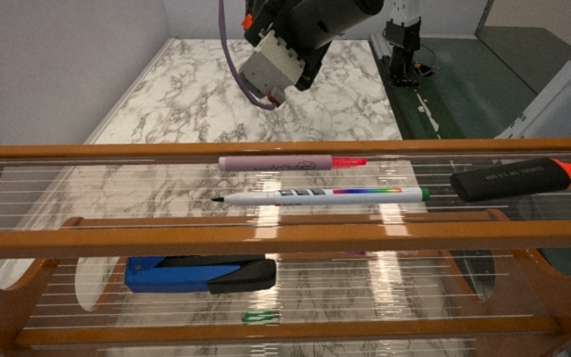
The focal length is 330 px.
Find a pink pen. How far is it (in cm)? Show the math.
Location: (333, 161)
Endpoints: (218, 164), (366, 162)
Apparent size = sqrt((366 - 218)^2 + (164 - 162)^2) = 148 px
True size: about 10.3 cm
Depth = focal length * true size / apparent size = 330 * 10.3 / 148 = 23.0 cm
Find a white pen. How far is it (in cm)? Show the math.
Location: (307, 195)
Endpoints: (211, 199), (429, 194)
Apparent size = sqrt((429 - 211)^2 + (199 - 194)^2) = 218 px
True size: about 13.7 cm
Depth = focal length * true size / apparent size = 330 * 13.7 / 218 = 20.7 cm
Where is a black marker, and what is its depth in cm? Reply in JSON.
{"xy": [470, 187], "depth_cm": 21.1}
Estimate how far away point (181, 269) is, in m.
0.30
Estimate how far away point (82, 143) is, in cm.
75.0
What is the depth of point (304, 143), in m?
0.26
